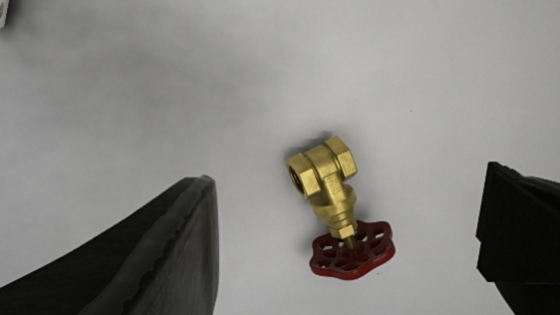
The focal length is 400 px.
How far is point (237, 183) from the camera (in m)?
0.223
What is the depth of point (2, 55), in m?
0.166
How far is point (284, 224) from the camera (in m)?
0.242
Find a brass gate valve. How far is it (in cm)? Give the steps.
Pixel: (318, 179)
Edges: (305, 152), (363, 275)
Size in the image = √((363 − 305)² + (275 − 152)²) = 136 px
Actual size ≈ 7.0 cm
Distance from the camera = focal length × actual size ÷ size in the image = 400 × 7.0 ÷ 136 = 20.6 cm
